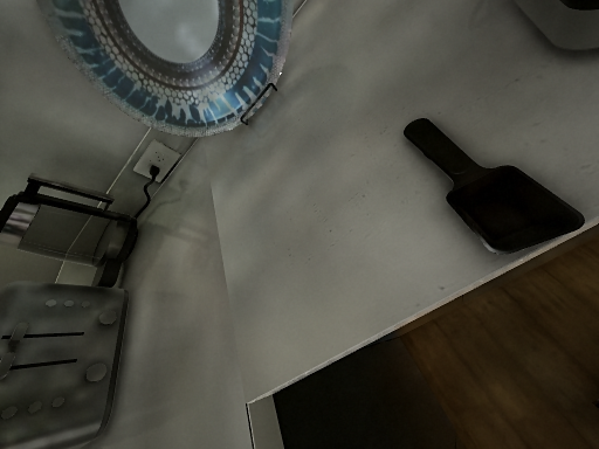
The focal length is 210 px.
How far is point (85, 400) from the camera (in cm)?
36.9
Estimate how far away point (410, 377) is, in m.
0.653
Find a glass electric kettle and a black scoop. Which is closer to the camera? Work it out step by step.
Glass electric kettle: pixel (31, 230), depth: about 48.1 cm
Black scoop: pixel (483, 206), depth: about 15.6 cm
Depths: 15.6 < 48.1
Closer to the camera: black scoop
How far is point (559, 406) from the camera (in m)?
0.635
